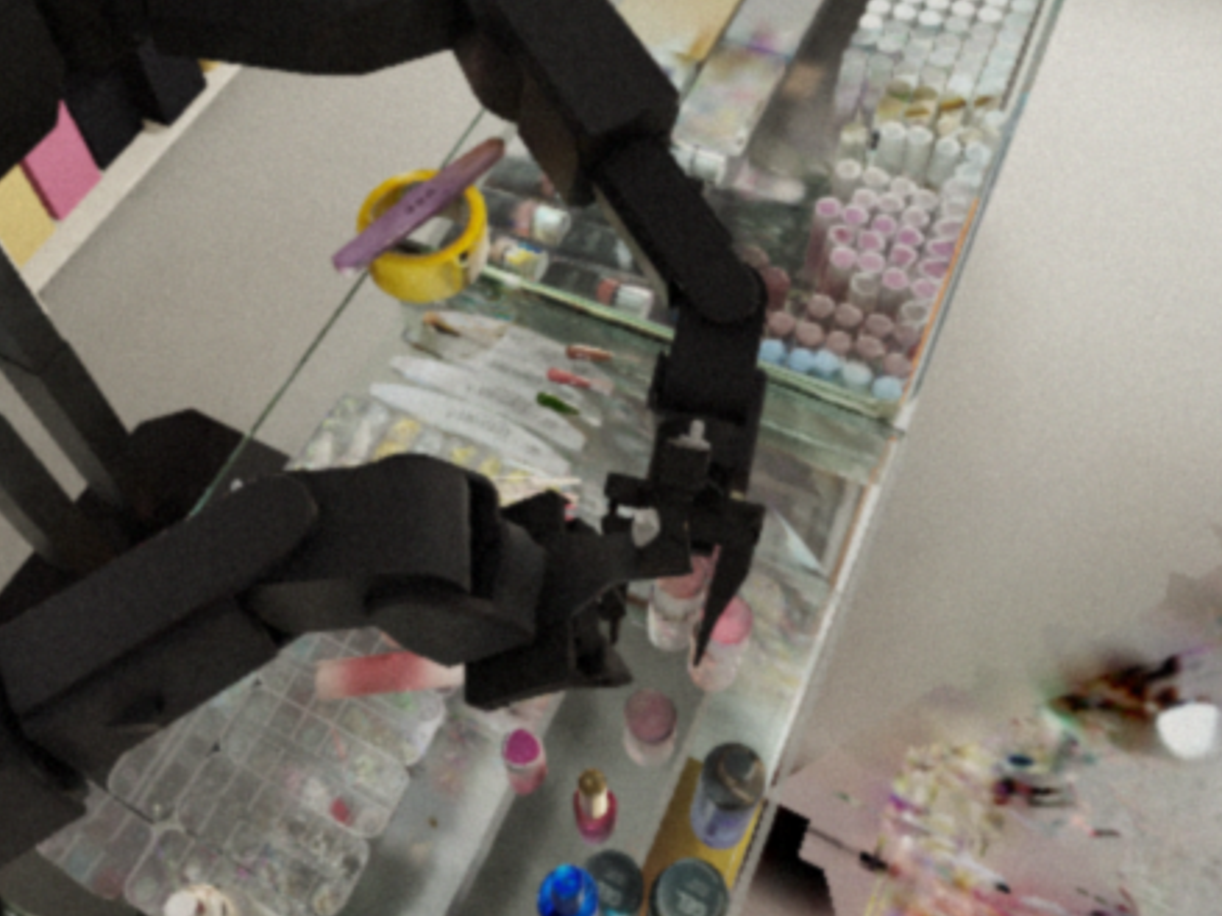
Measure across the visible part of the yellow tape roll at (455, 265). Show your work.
True size ≈ 9.8 cm
Edge pixels: (393, 295), (486, 222)
Apparent size = sqrt((486 - 393)^2 + (295 - 222)^2) = 118 px
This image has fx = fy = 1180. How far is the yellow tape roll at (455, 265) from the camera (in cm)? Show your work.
Distance from the camera = focal length * true size / apparent size = 1180 * 9.8 / 118 = 98.0 cm
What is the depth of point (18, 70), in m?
0.83
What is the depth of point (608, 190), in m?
0.83
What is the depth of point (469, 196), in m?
0.97
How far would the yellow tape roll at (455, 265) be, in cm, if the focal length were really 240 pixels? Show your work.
Distance from the camera = focal length * true size / apparent size = 240 * 9.8 / 118 = 19.9 cm
